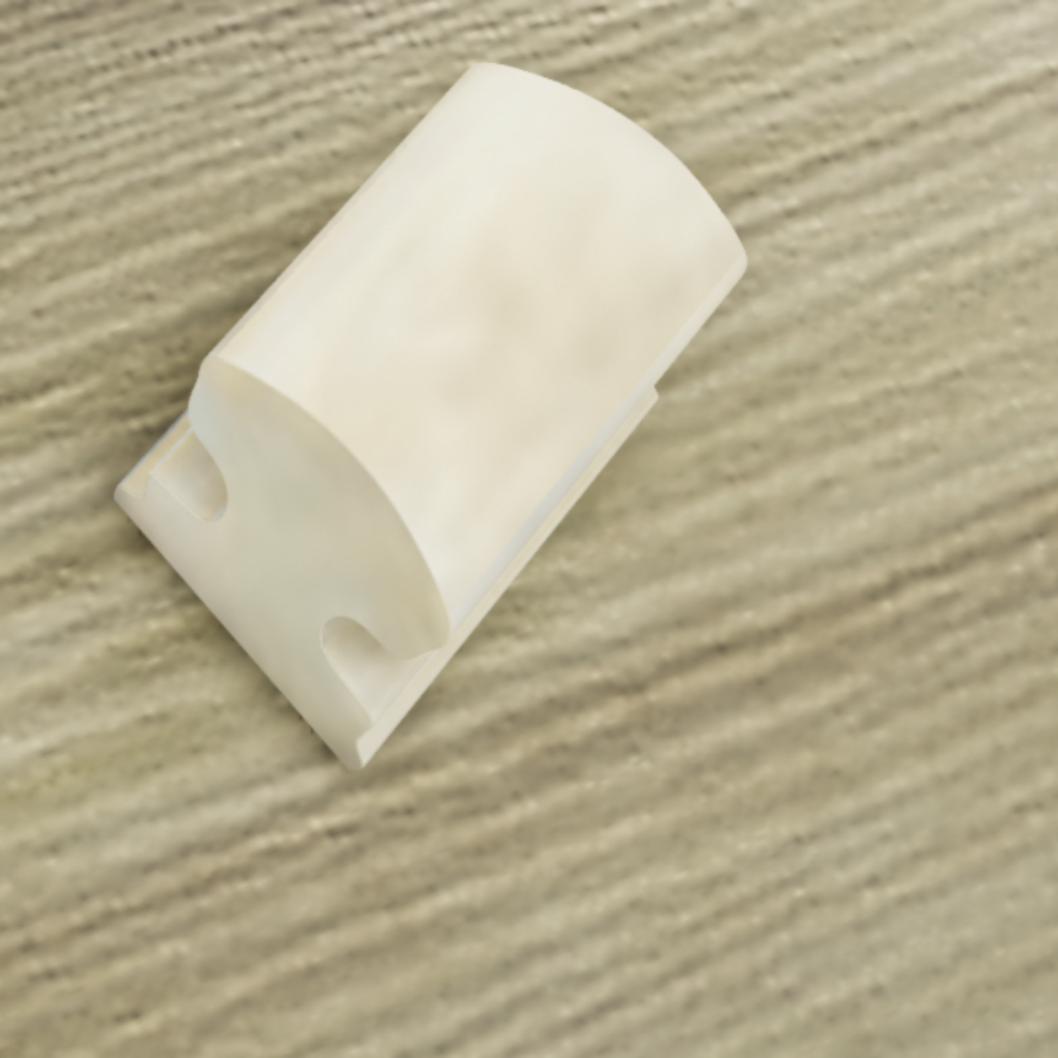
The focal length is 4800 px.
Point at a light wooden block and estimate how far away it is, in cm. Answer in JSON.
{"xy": [445, 392], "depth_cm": 40.9}
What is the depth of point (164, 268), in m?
0.44
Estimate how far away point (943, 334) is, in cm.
47.5
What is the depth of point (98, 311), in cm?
43.6
